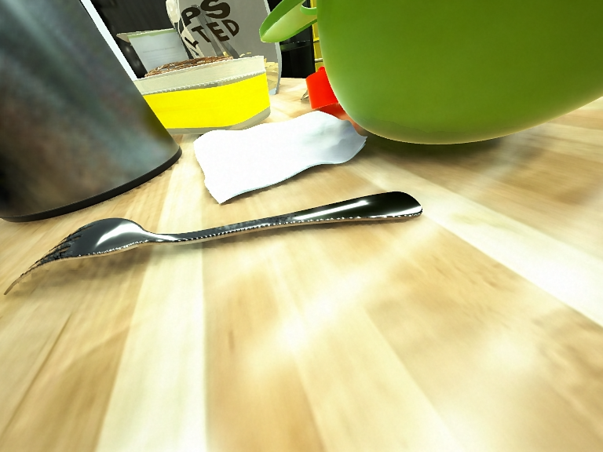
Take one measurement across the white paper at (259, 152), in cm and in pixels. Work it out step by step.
Actual size ≈ 14.1 cm
Opposite edges: (203, 171), (350, 122)
Apparent size = √((350 - 203)² + (171 - 122)²) = 155 px
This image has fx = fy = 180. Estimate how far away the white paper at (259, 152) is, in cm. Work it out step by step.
Depth = focal length × actual size / apparent size = 180 × 14.1 / 155 = 16.4 cm
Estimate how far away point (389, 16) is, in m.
0.071
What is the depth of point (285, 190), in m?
0.118
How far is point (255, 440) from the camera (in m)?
0.041
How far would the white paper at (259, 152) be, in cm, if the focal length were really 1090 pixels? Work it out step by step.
Depth = focal length × actual size / apparent size = 1090 × 14.1 / 155 = 99.2 cm
